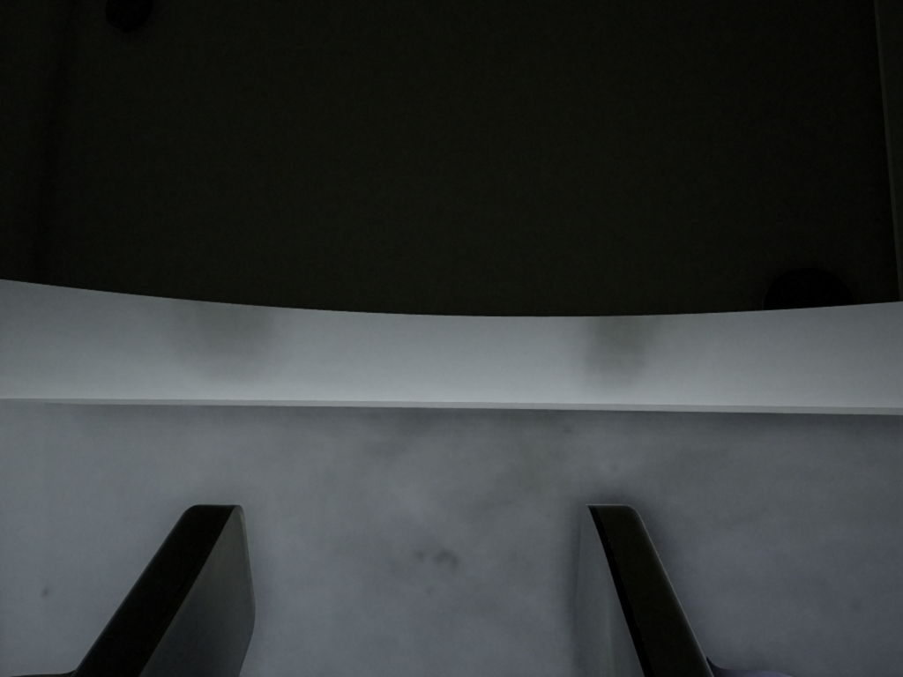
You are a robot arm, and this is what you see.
Measured along the approach axis, the fingertips are short of the spot at (586, 423) by 16 millimetres.
Measured along the approach axis, the fingertips are short of the spot at (820, 244) by 17 millimetres.
Measured along the approach axis, the fingertips are short of the spot at (271, 658) by 12 millimetres.
Aligning the TCP with the spot at (271, 658) requires a shift to the left.
To point right at the spot at (586, 423), I need to shift 28 millimetres right and 13 millimetres up.
Relative to the gripper, the spot at (820, 244) is on the right.
According to the wrist camera, the spot at (820, 244) sits relative to the claw's center line at 43 millimetres up.
